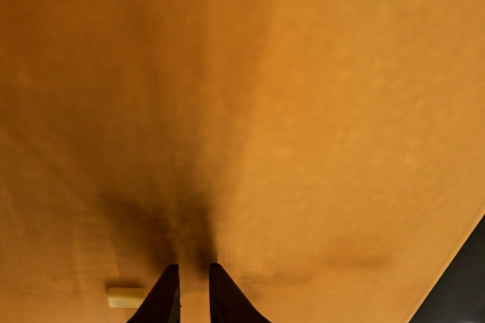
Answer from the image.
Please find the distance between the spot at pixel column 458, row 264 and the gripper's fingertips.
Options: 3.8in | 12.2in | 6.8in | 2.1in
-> 3.8in
